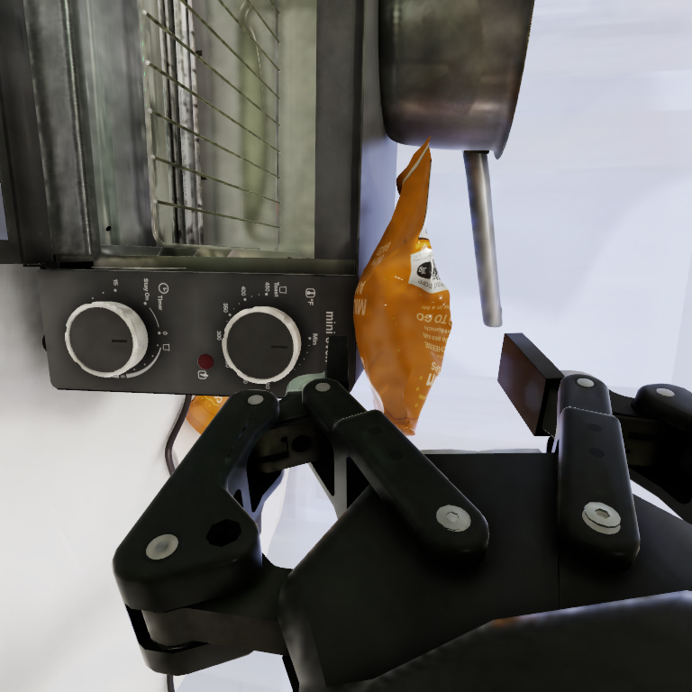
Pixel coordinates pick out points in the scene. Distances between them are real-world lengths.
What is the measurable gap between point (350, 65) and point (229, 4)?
10.59 inches

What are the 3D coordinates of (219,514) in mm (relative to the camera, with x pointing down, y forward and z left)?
(31, 78, 23)

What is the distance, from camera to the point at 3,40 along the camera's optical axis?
0.208 m

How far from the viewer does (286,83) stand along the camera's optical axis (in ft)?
1.391

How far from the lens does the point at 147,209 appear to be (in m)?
0.334

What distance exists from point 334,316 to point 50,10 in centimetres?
22.2

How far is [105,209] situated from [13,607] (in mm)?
264

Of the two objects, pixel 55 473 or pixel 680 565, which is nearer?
pixel 680 565

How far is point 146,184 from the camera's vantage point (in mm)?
331

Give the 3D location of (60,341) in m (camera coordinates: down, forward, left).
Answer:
(-0.003, 0.254, 0.171)

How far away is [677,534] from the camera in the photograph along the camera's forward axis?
0.249 feet

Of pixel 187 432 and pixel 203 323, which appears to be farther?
pixel 187 432

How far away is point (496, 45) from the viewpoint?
0.231 meters

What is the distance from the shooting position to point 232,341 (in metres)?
0.227

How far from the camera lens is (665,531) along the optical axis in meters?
0.077

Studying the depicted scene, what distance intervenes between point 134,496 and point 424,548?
379 mm

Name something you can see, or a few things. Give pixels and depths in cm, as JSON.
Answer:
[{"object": "orange snack bag", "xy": [405, 341], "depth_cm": 19.9}, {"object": "black power cord", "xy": [182, 416], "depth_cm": 43.3}, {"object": "silver saucepan", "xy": [478, 45], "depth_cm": 23.2}]

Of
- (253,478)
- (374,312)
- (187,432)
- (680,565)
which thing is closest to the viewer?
(680,565)
